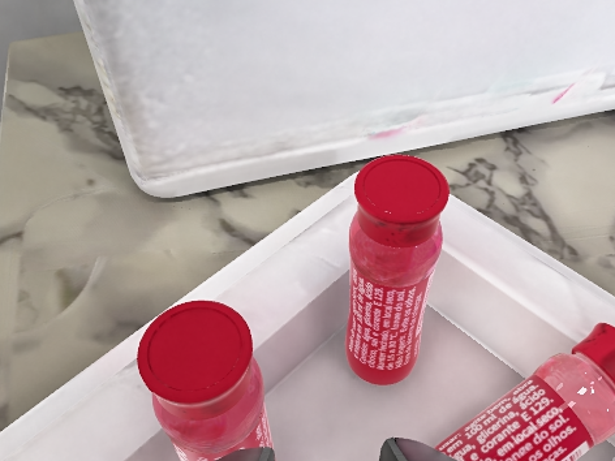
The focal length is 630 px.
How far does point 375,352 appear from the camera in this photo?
151 mm

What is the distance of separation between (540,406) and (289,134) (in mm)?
122

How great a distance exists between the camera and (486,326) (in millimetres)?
167

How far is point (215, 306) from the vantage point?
4.05 inches

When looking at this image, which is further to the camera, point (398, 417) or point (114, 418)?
point (398, 417)

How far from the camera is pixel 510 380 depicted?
165 mm

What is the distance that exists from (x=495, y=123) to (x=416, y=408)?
123 millimetres

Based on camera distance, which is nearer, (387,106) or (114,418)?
(114,418)

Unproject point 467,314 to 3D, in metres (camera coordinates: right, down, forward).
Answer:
(0.043, 0.023, 0.171)

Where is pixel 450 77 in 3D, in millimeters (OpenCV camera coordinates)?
(48, -52, 210)

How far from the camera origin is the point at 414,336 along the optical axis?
5.92 inches

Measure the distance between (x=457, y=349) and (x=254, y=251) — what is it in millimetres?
64

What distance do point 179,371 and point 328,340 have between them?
8.2 centimetres

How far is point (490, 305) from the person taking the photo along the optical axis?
16.3cm

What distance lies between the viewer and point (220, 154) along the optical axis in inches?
8.40

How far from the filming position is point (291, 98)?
20.0 cm
